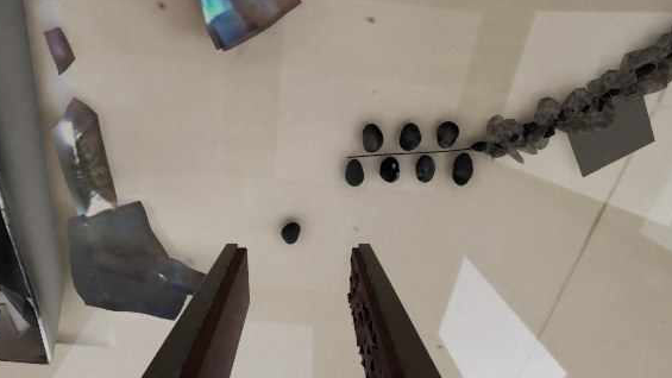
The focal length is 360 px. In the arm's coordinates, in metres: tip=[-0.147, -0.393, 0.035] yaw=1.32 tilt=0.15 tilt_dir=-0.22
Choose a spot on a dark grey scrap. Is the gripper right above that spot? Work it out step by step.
Dark grey scrap: pixel (117, 265)
Where the gripper would land: (300, 149)
Error right in the image ≈ -0.131 m
Error up in the image ≈ -0.081 m
Image right, in the arm's axes = (cos(yaw), sin(yaw)) = (cos(1.32), sin(1.32)) = (0.248, 0.969)
Image up, in the arm's axes = (-sin(yaw), cos(yaw)) = (-0.969, 0.248)
Move = error right × image right + error up × image up = -0.131 × (0.248, 0.969) + (-0.081) × (-0.969, 0.248) = (0.046, -0.147) m
Target = tip + move = (-0.147, -0.393) + (0.046, -0.147) = (-0.101, -0.540) m
Distance to move = √(0.046² + (-0.147)²) = 0.154 m
Lined up (within 0.02 m)? 0.154 ≥ 0.02, so no
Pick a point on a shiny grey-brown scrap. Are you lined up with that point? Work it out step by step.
Shiny grey-brown scrap: pixel (76, 167)
Where the gripper would land: (300, 149)
Error right in the image ≈ -0.142 m
Error up in the image ≈ -0.010 m
Image right, in the arm's axes = (cos(yaw), sin(yaw)) = (cos(1.32), sin(1.32)) = (0.248, 0.969)
Image up, in the arm's axes = (-sin(yaw), cos(yaw)) = (-0.969, 0.248)
Move = error right × image right + error up × image up = -0.142 × (0.248, 0.969) + (-0.010) × (-0.969, 0.248) = (-0.026, -0.140) m
Target = tip + move = (-0.147, -0.393) + (-0.026, -0.140) = (-0.173, -0.533) m
Distance to move = √((-0.026)² + (-0.140)²) = 0.142 m
Lined up (within 0.02 m)? 0.142 ≥ 0.02, so no
